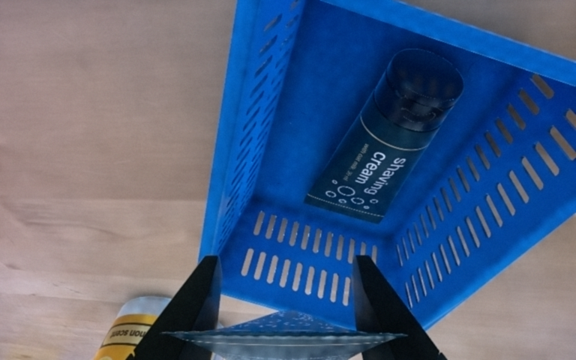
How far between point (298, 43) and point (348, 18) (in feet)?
0.073

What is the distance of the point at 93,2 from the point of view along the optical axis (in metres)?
0.157

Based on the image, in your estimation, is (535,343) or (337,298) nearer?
(337,298)

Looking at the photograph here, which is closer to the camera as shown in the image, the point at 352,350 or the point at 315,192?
the point at 352,350

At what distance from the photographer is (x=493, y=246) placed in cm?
13.9

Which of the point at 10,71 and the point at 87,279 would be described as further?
the point at 87,279

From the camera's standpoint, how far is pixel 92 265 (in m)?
0.313

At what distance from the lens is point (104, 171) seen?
0.750 ft

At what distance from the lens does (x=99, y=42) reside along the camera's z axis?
169mm

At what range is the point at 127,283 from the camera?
324 millimetres

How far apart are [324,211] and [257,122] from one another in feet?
0.290

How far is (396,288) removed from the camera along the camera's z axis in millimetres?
202

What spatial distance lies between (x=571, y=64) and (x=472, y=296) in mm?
206

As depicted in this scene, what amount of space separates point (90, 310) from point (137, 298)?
86mm

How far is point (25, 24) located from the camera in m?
0.169

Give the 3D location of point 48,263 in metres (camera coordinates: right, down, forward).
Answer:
(-0.212, 0.074, 0.324)

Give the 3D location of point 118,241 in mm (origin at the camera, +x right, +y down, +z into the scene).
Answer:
(-129, 47, 280)
